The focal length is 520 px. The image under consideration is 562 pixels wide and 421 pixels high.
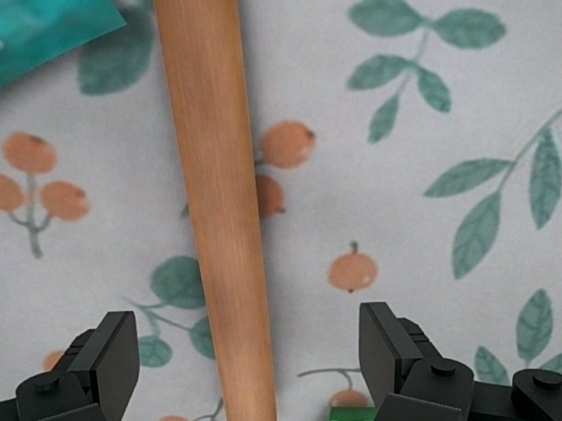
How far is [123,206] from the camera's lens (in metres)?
0.218

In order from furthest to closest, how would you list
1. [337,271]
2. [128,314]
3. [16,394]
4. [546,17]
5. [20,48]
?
[337,271], [546,17], [20,48], [128,314], [16,394]

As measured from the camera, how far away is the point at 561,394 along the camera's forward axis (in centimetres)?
9.9

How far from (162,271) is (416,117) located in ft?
0.421

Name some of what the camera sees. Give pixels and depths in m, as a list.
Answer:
- wooden rod [229, 242]: 0.201 m

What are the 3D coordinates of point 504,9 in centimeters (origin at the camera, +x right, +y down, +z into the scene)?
(8.0, -7.2, 19.3)

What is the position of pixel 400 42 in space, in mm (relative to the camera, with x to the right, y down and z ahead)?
(44, -61, 196)

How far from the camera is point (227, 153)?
18.5 centimetres

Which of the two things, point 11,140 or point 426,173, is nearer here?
point 11,140

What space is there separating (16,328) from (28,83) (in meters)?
0.123

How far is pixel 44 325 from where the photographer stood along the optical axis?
246mm

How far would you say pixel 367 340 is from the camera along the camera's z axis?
142 millimetres

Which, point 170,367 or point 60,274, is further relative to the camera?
point 170,367

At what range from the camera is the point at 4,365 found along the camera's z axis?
25.6cm

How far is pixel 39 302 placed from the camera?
23.9 centimetres

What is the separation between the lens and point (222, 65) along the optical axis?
171 mm

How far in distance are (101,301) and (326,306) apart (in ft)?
0.353
